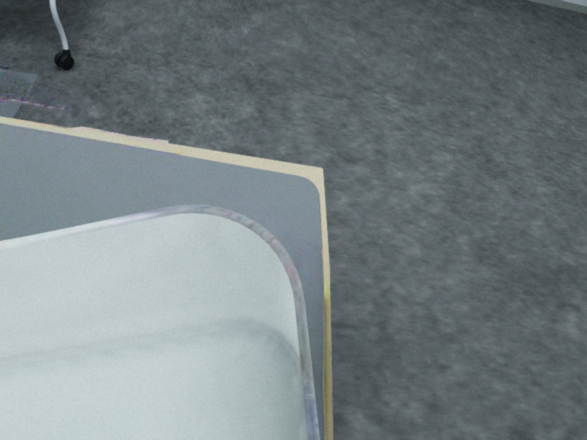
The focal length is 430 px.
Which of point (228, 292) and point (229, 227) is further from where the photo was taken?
point (228, 292)

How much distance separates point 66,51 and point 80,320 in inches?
67.94

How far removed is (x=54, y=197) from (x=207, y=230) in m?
0.302

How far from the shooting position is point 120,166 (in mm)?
427

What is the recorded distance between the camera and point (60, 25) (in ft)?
5.008

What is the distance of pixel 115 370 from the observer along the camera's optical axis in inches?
8.36

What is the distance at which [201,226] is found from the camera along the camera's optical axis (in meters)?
0.154

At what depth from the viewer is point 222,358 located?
20.7cm

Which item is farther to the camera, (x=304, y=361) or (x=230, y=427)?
(x=230, y=427)

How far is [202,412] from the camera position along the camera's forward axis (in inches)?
7.66

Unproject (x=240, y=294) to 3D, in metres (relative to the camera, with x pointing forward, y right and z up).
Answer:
(0.189, -0.024, -0.033)

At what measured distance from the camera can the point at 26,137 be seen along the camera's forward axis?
0.425m

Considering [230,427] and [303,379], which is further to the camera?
[230,427]

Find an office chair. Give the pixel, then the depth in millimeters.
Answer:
[66, 64], 1611 millimeters

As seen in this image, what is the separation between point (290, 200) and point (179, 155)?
128 mm

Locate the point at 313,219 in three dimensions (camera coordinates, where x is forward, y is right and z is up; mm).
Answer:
(438, 20, 0)

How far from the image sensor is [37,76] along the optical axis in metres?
1.578

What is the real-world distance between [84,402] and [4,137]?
1.084ft
